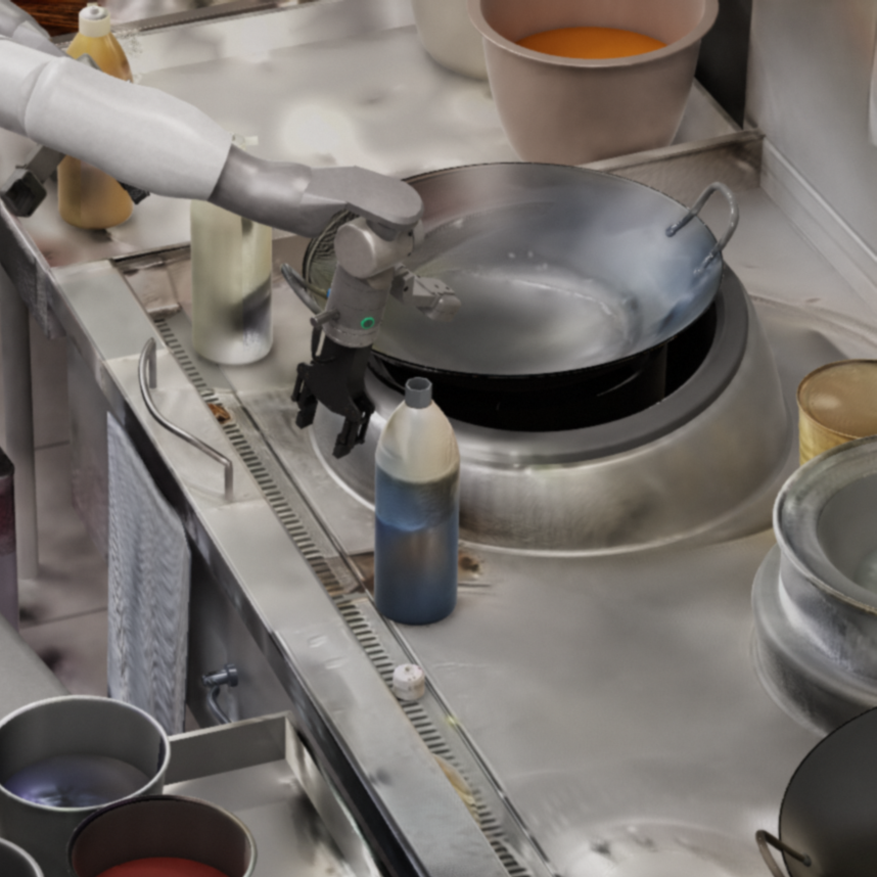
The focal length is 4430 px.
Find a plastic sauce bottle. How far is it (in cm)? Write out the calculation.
Pixel: (413, 572)
Opposite edges: (375, 500), (458, 501)
Size in the image = √((458 - 375)² + (501 - 500)²) = 83 px
True size ≈ 8.6 cm
Distance = focal length × true size / size in the image = 4430 × 8.6 / 83 = 459.0 cm
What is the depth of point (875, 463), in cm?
460.0
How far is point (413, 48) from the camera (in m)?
5.672
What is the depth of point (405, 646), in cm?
460.3
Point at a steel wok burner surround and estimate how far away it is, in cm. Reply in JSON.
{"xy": [587, 513], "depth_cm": 472.6}
